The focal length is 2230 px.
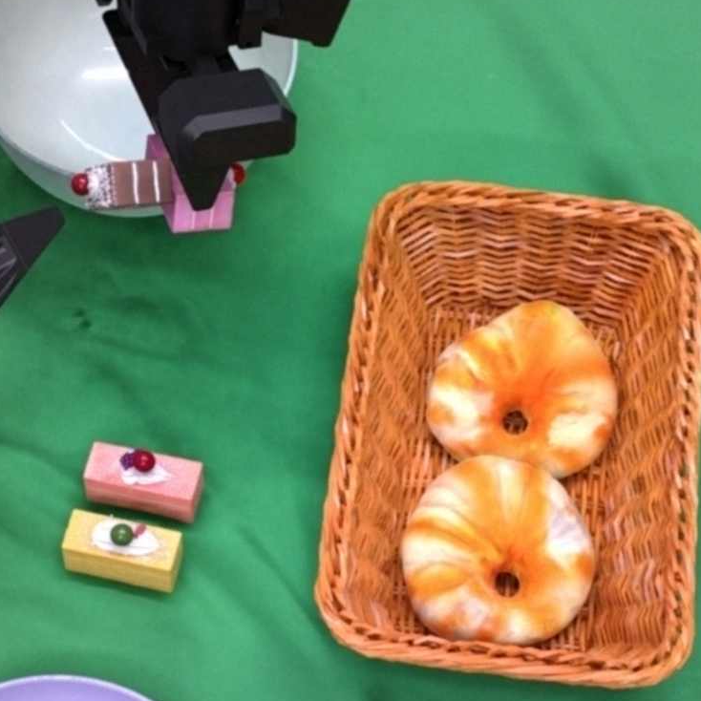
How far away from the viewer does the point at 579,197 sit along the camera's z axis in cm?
130.2

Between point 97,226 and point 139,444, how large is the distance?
155mm

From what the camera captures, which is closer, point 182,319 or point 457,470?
point 457,470

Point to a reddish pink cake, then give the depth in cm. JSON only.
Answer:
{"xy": [160, 491], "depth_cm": 126.1}

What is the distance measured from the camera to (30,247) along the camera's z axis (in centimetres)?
114.1

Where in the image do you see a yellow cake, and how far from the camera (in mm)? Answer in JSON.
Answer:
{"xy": [137, 542], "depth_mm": 1239}

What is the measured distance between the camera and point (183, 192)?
3.900 feet

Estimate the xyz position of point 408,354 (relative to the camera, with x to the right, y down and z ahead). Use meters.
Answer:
(0.034, 0.003, 1.312)

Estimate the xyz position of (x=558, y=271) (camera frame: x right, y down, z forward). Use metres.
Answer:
(0.125, -0.047, 1.337)

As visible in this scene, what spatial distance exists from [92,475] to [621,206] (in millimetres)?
343

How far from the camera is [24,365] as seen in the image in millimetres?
1333

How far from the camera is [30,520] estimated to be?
1.284 meters

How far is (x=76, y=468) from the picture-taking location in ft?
4.266

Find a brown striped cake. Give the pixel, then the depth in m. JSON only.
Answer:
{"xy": [118, 195], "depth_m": 1.176}

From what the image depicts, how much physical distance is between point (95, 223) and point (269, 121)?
31.3cm

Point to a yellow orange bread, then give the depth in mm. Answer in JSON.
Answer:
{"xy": [552, 550], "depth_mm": 1234}

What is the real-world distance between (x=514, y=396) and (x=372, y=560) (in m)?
0.131

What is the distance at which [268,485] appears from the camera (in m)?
1.302

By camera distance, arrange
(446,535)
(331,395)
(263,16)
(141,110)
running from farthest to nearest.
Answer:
(141,110) → (331,395) → (446,535) → (263,16)

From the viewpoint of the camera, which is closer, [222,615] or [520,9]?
[222,615]

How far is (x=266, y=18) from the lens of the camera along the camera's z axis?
1.138 metres
